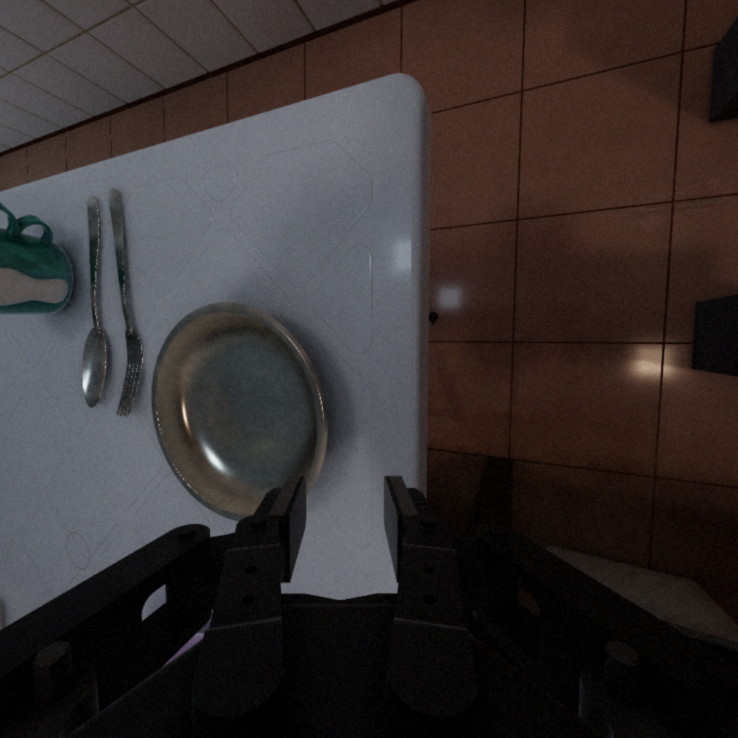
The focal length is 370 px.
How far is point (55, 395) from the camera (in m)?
0.417
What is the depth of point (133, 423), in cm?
36.7
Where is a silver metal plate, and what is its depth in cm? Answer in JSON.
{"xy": [262, 417], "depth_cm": 29.8}
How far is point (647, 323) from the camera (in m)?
0.805
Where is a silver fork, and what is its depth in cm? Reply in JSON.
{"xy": [132, 374], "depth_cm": 35.4}
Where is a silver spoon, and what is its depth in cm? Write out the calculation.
Location: (98, 360)
Opposite edges: (94, 196), (94, 406)
Apparent span = 406 - 196 = 210 px
Actual span ~ 20.7 cm
Depth = focal length * actual span / apparent span = 370 * 20.7 / 210 = 36.5 cm
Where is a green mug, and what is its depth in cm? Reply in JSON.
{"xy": [37, 279], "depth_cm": 34.4}
